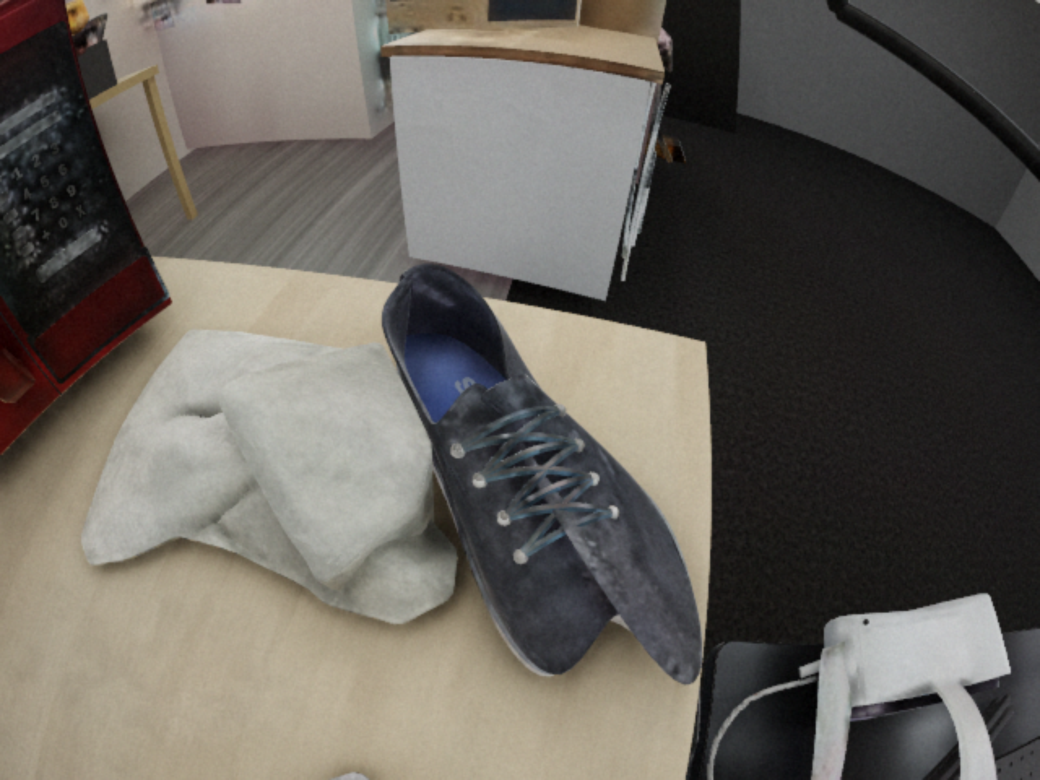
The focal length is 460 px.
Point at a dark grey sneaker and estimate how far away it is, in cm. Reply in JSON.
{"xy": [613, 548], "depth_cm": 16.3}
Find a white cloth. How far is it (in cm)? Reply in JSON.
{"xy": [288, 411], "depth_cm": 15.0}
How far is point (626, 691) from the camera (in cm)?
17.0
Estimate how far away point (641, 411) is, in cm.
26.8
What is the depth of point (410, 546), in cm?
17.9
